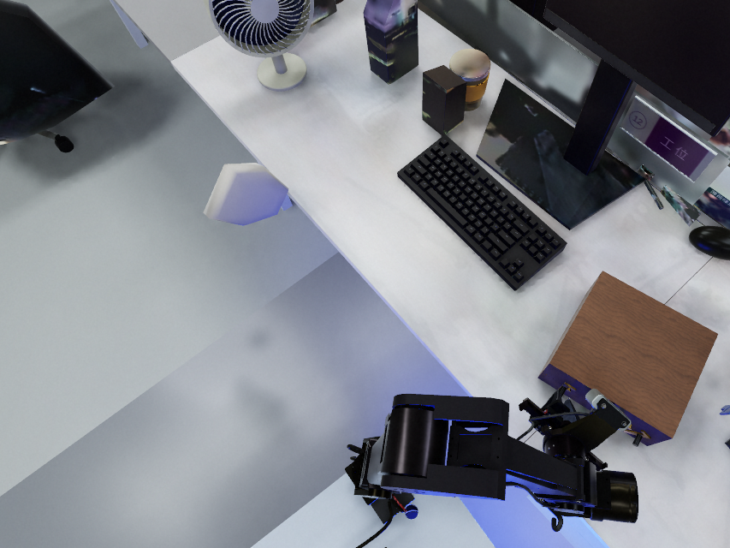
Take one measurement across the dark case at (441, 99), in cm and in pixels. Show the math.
Actual size: about 9.5 cm
Endpoints: (421, 99), (465, 101)
Size in pixels = sqrt((465 - 421)^2 + (101 - 99)^2) = 44 px
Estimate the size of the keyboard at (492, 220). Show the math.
Actual size: about 35.9 cm
Endpoints: (421, 153), (542, 268)
Size in pixels = sqrt((542 - 421)^2 + (268 - 153)^2) = 167 px
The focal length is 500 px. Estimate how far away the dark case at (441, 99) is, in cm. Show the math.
Distance from the camera = focal length * actual size / size in pixels = 500 * 9.5 / 44 = 108.0 cm
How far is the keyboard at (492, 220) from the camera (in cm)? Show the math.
Distance from the camera = focal length * actual size / size in pixels = 500 * 35.9 / 167 = 107.5 cm
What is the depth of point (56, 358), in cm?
167.9
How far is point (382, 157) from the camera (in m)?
1.11
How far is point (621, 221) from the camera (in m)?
1.04
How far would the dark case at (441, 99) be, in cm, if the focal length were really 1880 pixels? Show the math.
Distance from the camera = focal length * actual size / size in pixels = 1880 * 9.5 / 44 = 405.9 cm
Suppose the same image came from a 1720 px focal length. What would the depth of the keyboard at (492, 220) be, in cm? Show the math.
Distance from the camera = focal length * actual size / size in pixels = 1720 * 35.9 / 167 = 369.7 cm
